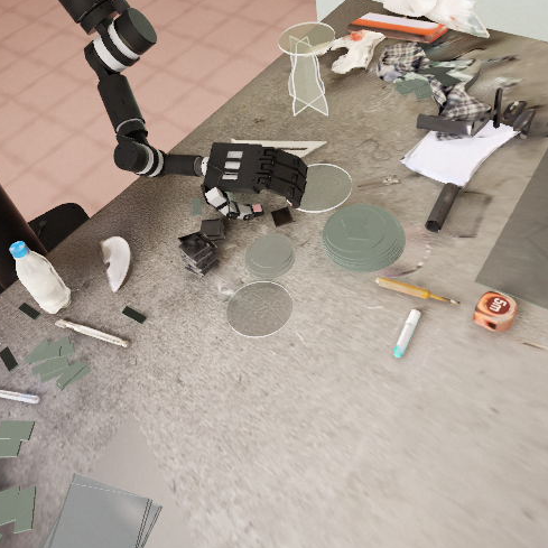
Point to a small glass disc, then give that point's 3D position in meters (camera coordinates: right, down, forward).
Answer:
(278, 252), at (0.010, -0.049, 1.386)

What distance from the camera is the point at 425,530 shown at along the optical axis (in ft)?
3.25

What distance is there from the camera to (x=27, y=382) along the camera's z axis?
4.229 feet

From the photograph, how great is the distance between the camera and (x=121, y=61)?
144.6 cm

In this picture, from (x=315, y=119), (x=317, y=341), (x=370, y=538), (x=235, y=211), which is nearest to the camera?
(x=370, y=538)

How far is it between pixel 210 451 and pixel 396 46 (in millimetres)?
1330

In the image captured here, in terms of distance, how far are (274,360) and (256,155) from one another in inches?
18.21

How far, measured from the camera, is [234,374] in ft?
4.02

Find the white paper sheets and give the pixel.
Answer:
(448, 154)

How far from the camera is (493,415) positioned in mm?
1094

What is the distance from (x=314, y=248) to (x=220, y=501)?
0.60 metres

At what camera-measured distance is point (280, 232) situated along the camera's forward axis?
144.6cm

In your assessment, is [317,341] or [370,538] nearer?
[370,538]

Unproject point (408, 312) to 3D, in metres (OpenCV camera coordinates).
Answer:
(0.279, 0.079, 1.255)

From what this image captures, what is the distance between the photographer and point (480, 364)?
3.800 ft

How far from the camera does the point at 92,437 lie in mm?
1186

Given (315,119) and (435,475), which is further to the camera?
(315,119)

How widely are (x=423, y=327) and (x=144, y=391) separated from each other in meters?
0.58

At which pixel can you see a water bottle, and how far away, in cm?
(36, 271), 128.4 cm

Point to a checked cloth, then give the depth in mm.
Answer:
[396, 58], 1786 mm

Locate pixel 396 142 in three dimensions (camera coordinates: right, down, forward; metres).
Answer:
(0.319, -0.342, 1.579)

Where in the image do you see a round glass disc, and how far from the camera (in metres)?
(250, 313), 1.310 metres
